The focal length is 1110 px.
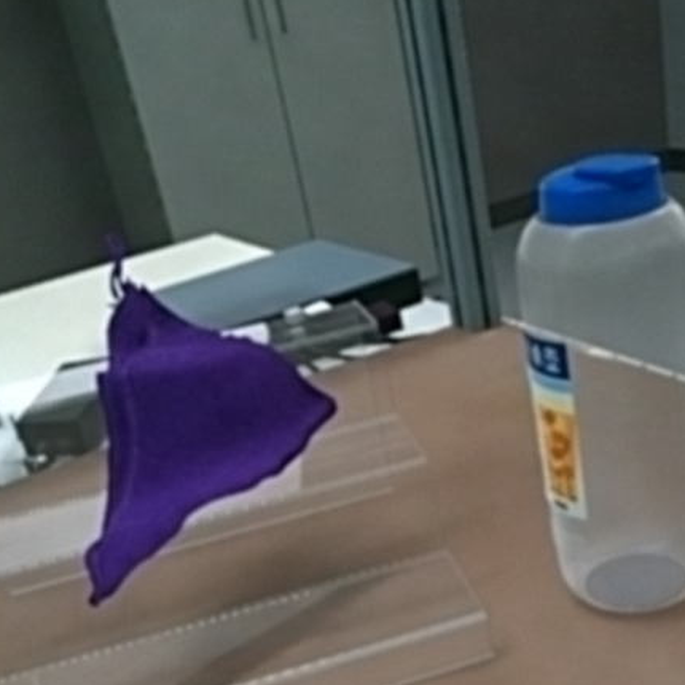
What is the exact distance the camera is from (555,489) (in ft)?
1.998

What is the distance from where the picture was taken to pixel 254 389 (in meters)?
0.695

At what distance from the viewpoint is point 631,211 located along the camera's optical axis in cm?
54.9

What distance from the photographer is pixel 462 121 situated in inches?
42.56

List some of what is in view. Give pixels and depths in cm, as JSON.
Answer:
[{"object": "purple towel", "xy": [172, 443], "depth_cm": 68.9}, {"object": "translucent bottle", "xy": [598, 327], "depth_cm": 55.1}]

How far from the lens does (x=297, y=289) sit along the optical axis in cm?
129.9

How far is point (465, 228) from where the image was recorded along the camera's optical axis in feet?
3.624

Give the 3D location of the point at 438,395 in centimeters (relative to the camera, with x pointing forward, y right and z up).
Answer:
(99.7, 8.7, -4.8)

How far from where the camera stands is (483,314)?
114.7 cm

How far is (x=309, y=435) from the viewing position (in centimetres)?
68.9
